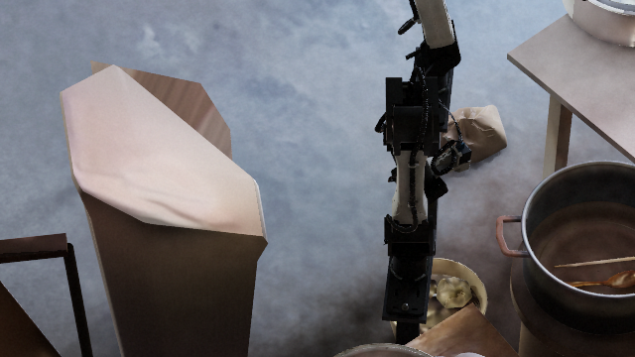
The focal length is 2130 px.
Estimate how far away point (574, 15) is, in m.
4.304
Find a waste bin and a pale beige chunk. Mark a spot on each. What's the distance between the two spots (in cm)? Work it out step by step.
Waste bin: pixel (477, 286), depth ≈ 439.4 cm
Pale beige chunk: pixel (456, 292), depth ≈ 437.4 cm
Offset in the image plane ≈ 4.6 cm
Depth offset = 439.4 - 437.4 = 2.0 cm
Total distance = sqrt(offset in the image plane^2 + depth offset^2) = sqrt(4.6^2 + 2.0^2) = 5.0 cm
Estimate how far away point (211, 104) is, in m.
4.555
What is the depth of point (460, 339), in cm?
381.9
